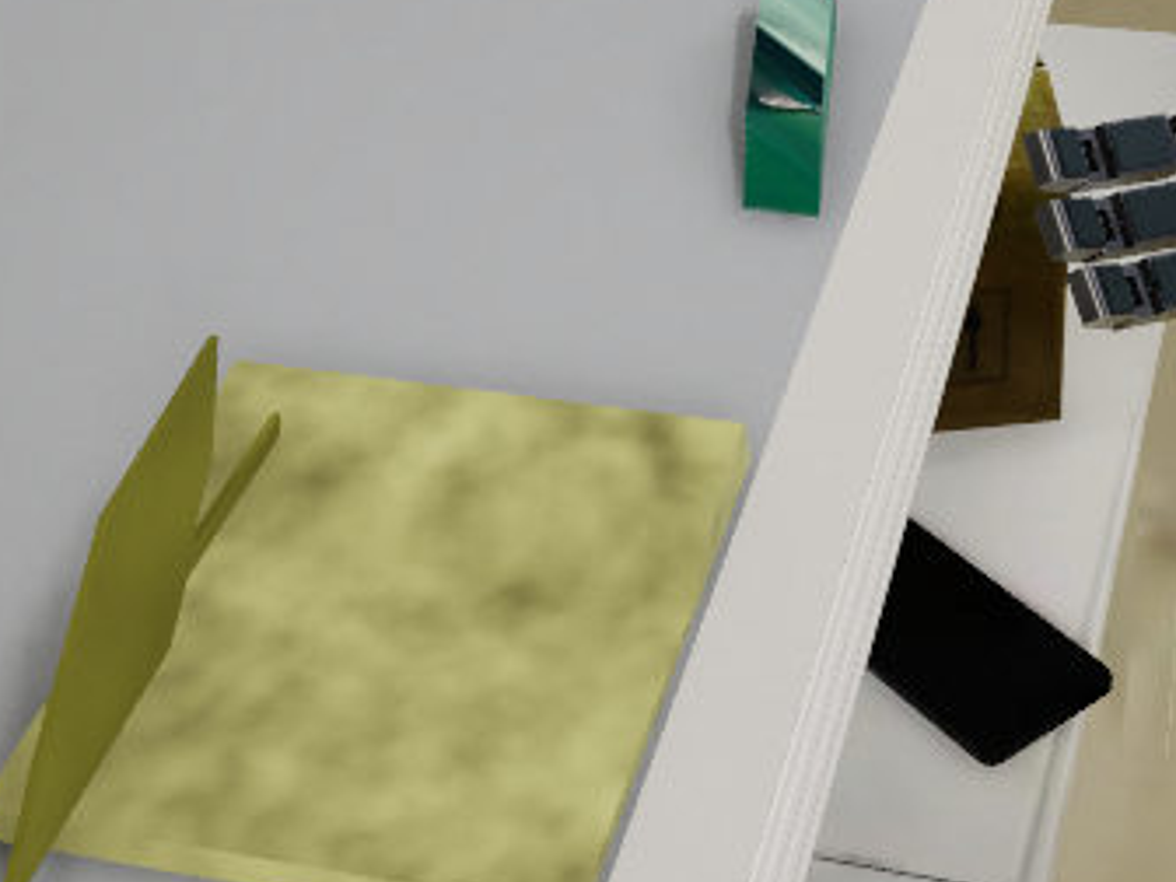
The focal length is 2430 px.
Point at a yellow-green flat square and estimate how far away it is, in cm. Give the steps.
Location: (460, 600)
Endpoints: (70, 623), (653, 719)
Size in the image = sqrt((653 - 70)^2 + (719 - 623)^2) = 591 px
Actual size ≈ 11.2 cm
Depth = focal length * actual size / size in the image = 2430 * 11.2 / 591 = 46.1 cm
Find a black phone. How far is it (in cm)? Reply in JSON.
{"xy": [967, 687], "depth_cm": 112.4}
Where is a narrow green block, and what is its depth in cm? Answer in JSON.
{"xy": [785, 33], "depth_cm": 65.7}
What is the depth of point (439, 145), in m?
0.648
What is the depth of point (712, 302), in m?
0.585
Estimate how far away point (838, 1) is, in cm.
69.6
